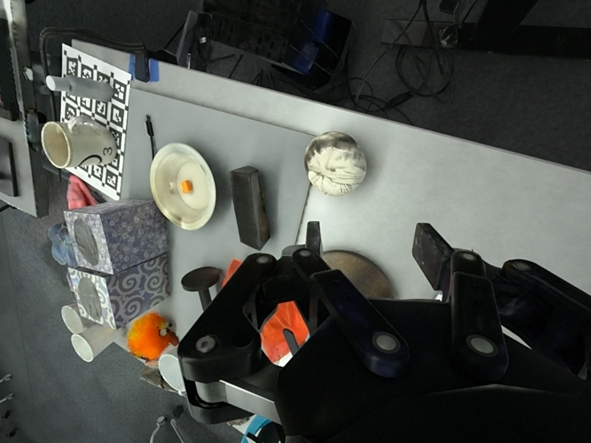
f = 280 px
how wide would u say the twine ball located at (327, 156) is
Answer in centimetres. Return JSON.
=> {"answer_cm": 8.6}
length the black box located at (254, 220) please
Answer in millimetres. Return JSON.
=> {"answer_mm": 138}
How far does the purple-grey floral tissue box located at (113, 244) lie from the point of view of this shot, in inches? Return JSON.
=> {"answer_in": 19.6}
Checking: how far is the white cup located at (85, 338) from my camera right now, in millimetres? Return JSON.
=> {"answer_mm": 680}
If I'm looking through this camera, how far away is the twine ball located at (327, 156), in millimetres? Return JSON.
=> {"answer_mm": 362}
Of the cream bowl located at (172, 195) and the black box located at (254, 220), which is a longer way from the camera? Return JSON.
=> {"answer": "cream bowl"}
